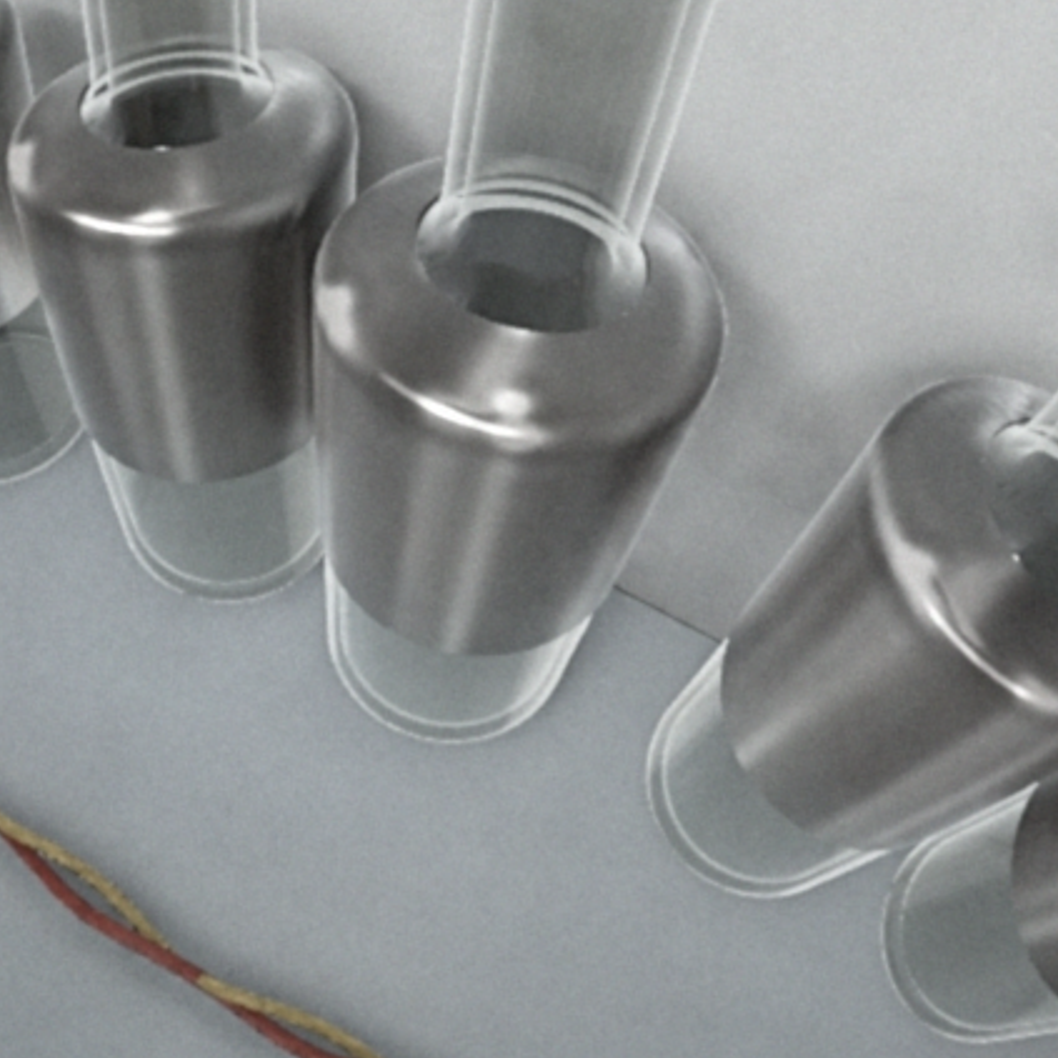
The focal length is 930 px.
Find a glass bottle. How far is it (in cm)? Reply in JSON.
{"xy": [488, 446], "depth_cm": 10.1}
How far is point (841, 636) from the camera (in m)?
0.110
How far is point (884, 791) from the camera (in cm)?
11.4
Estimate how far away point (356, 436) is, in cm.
11.2
